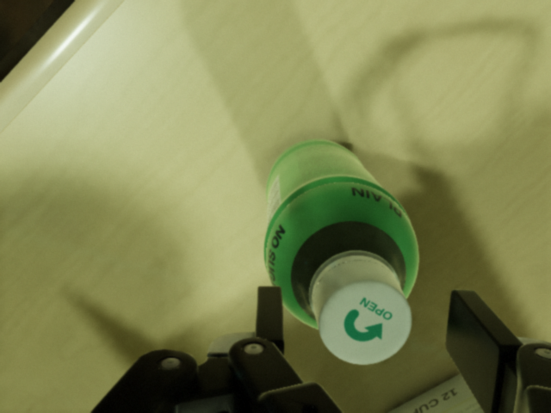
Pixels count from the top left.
Question: depth from camera for pixel column 525, row 283
Answer: 0.382 m

Question: nearer the camera? pixel column 51, row 110 or pixel column 372, row 190
Answer: pixel column 372, row 190

Question: What's the distance to pixel column 3, row 53 from the camera position?
Answer: 1.072 m

Question: How far back from the lens is pixel column 171, row 207?
Answer: 0.367 m

Question: how far pixel column 3, row 53 from pixel column 212, row 46
Answer: 0.927 m

Question: What's the depth to pixel column 212, row 46?
Answer: 0.339 m

